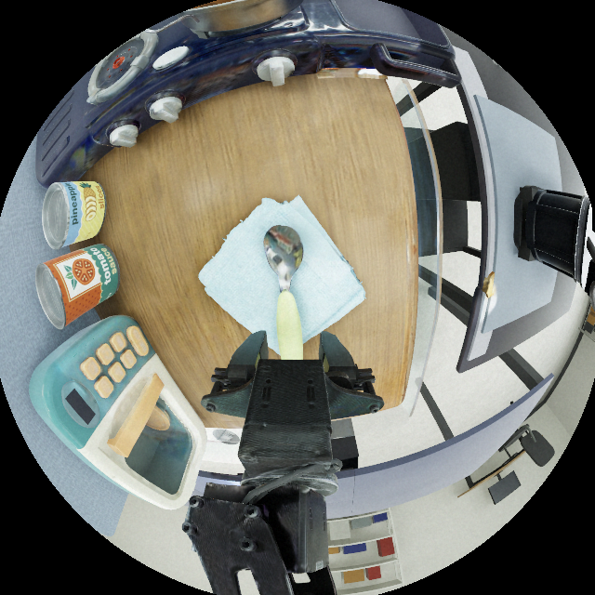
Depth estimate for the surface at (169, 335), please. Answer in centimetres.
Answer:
about 20.7 cm
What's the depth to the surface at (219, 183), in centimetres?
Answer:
about 14.8 cm
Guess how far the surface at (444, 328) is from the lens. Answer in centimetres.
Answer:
about 101.4 cm
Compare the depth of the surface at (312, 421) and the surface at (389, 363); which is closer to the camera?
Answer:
the surface at (312, 421)
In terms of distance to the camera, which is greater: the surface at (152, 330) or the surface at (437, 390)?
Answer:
the surface at (437, 390)
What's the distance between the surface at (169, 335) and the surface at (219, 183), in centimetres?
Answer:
about 16.9 cm
